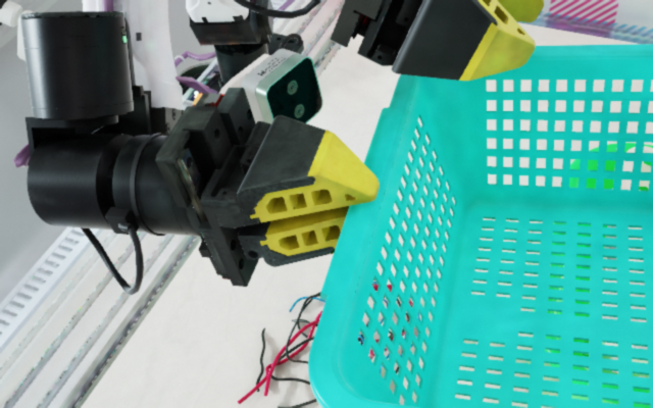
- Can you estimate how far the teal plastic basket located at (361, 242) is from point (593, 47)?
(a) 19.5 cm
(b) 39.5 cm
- a
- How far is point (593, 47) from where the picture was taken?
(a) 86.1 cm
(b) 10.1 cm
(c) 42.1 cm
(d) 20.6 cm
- c
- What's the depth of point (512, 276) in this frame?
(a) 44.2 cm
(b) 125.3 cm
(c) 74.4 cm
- a
